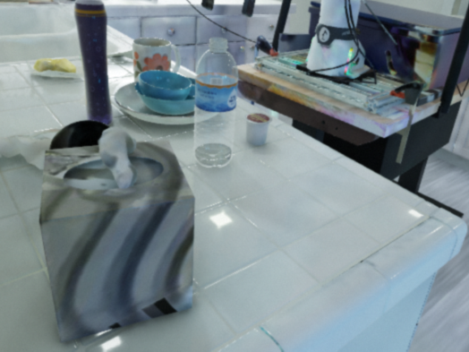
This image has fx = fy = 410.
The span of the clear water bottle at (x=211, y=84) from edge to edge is 6 cm.
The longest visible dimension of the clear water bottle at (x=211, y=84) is 19 cm.
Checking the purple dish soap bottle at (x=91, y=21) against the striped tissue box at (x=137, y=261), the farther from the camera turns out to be the purple dish soap bottle.
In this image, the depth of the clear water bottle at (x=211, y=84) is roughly 57 cm.
